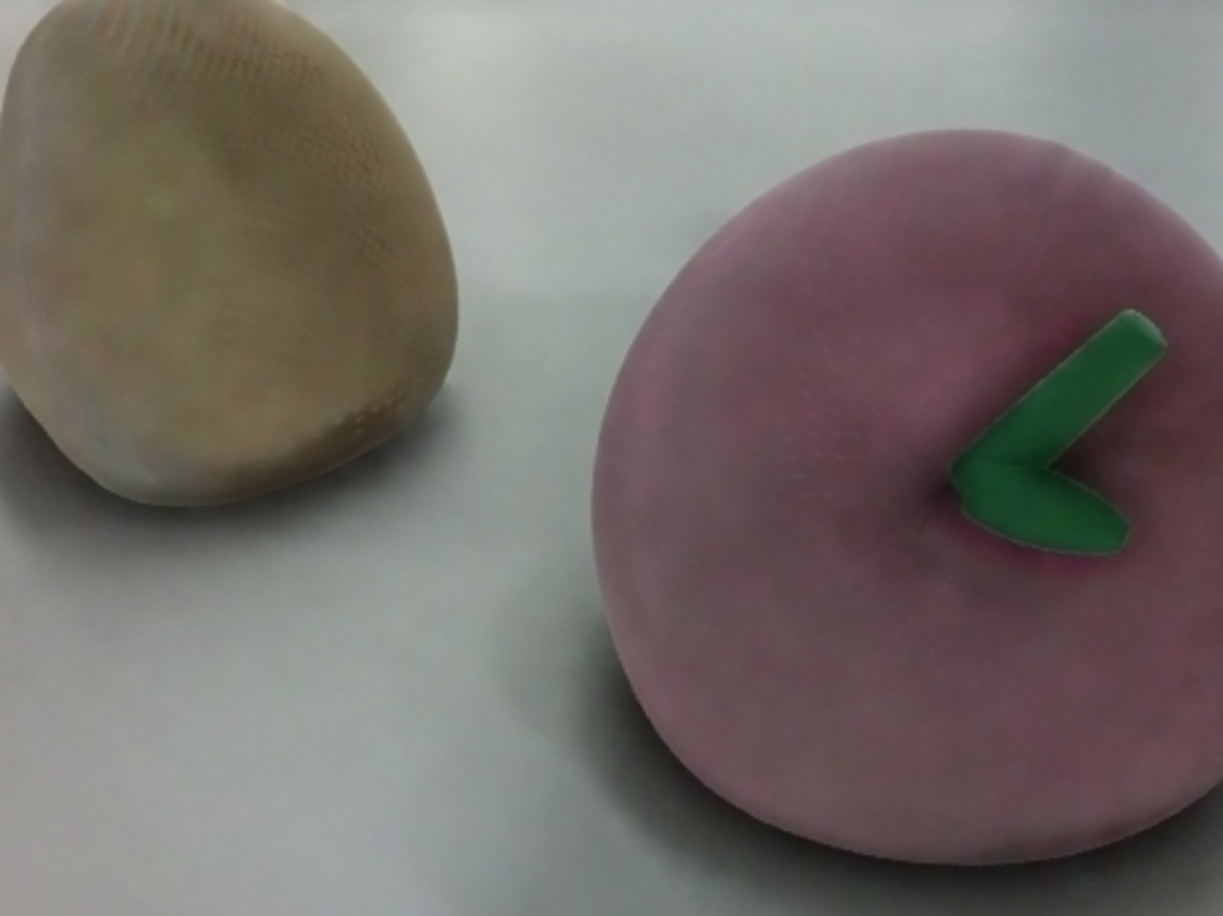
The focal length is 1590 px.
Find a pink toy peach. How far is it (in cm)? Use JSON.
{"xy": [1084, 554], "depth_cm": 12.8}
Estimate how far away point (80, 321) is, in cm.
17.4
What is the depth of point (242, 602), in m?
0.168
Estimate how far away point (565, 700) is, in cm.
15.7
